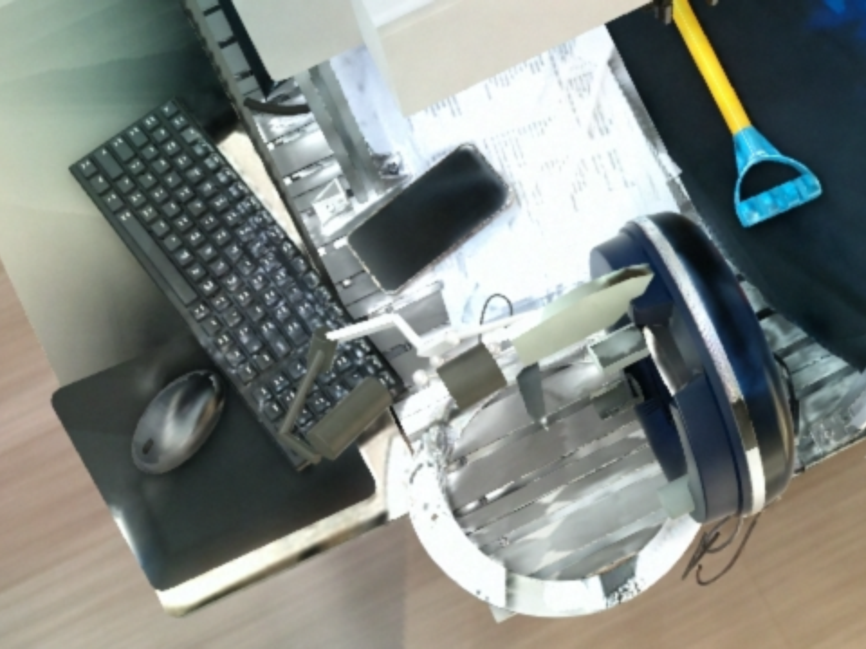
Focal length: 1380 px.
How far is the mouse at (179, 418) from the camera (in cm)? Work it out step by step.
True size ≈ 10.8 cm
Endpoints: (140, 468), (216, 373)
Size in pixels = √((216 − 140)² + (468 − 373)²) = 122 px
Distance from the camera = focal length × true size ÷ size in pixels = 1380 × 10.8 ÷ 122 = 122.2 cm
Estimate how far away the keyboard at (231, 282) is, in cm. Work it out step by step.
True size ≈ 12.5 cm
Endpoints: (182, 320), (290, 238)
Size in pixels = √((290 − 182)² + (320 − 238)²) = 136 px
Distance from the camera = focal length × true size ÷ size in pixels = 1380 × 12.5 ÷ 136 = 126.8 cm
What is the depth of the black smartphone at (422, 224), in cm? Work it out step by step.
True size ≈ 15.2 cm
Endpoints: (364, 270), (494, 169)
Size in pixels = √((494 − 364)² + (270 − 169)²) = 165 px
Distance from the camera = focal length × true size ÷ size in pixels = 1380 × 15.2 ÷ 165 = 127.1 cm
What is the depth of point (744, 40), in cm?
132.6
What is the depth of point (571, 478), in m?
1.226
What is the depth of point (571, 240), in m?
1.273
